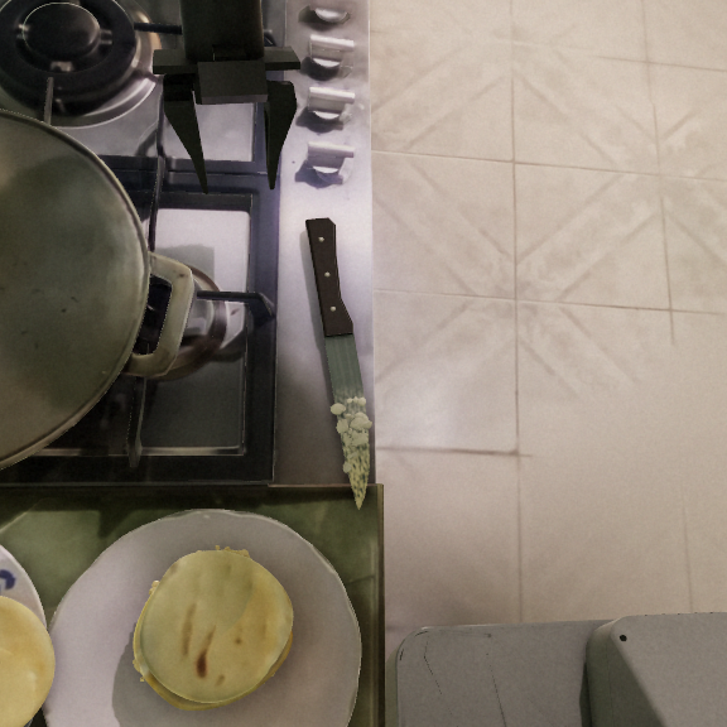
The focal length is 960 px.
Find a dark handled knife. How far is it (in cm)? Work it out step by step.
Pixel: (327, 264)
Opposite edges: (314, 218), (365, 493)
Span in the image = √((365 - 314)² + (493 - 218)²) = 280 px
Real span ≈ 24.3 cm
Distance = focal length × real span / span in the image = 960 × 24.3 / 280 = 83.3 cm
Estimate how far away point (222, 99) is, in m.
0.63
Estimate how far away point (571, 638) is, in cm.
139.6
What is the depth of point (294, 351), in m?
0.80
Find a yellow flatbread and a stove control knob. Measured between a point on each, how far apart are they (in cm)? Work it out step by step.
Yellow flatbread: at (218, 648), depth ≈ 66.0 cm
Stove control knob: at (337, 164), depth ≈ 85.9 cm
Offset across the image ≈ 37.6 cm
Depth offset = 85.9 - 66.0 = 19.9 cm
Distance = √(offset across the image² + depth offset²) = √(37.6² + 19.9²) = 42.5 cm
